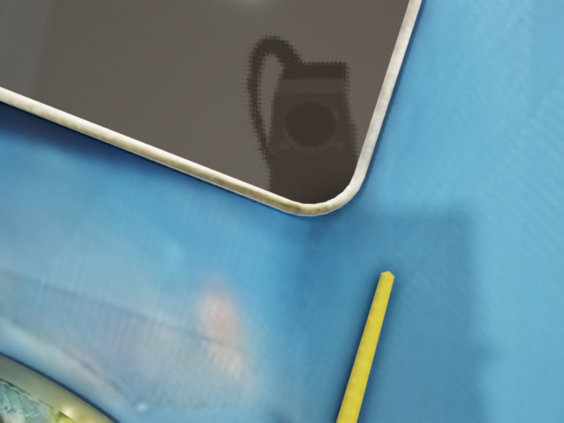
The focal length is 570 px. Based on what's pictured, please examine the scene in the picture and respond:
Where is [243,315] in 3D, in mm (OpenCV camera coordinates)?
(-9, 25, 139)

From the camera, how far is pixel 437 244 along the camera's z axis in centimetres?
13.3

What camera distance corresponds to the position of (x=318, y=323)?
0.138m

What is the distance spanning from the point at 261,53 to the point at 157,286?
6.1 cm

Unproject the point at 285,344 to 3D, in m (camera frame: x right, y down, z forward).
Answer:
(0.001, 0.033, 0.139)

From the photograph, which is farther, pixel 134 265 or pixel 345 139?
pixel 134 265

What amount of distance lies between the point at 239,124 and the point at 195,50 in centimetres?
1.8

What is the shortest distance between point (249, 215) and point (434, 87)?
0.051 m

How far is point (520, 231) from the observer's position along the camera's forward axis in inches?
5.19

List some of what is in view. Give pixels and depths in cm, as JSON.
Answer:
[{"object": "yellow handled paintbrush", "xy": [366, 358], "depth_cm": 13.3}]

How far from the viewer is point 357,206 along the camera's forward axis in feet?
0.436

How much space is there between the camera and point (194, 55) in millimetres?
117

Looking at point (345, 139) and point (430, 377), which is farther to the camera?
point (430, 377)

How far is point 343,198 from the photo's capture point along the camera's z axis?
12.0cm

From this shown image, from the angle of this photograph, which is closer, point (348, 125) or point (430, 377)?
point (348, 125)

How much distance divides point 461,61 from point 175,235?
7.7 cm

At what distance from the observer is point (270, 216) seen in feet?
0.441

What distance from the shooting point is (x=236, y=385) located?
14.1 cm
